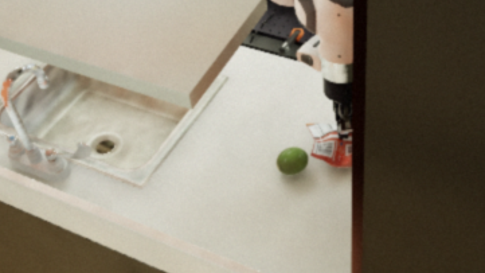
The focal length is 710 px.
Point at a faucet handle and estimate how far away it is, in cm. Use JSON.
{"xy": [83, 151], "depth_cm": 139.9}
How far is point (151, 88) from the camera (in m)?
0.898
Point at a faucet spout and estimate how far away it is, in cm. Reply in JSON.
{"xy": [8, 86], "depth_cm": 134.1}
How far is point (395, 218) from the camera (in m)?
0.848
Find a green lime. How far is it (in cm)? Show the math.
Position in the image: (289, 159)
Opposite edges: (280, 172), (303, 150)
Span in the image = sqrt((303 - 280)^2 + (172 - 150)^2) = 32 px
Real span: about 6.3 cm
Distance = focal length * real span / span in the image = 710 * 6.3 / 32 = 139.8 cm
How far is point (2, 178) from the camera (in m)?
1.359
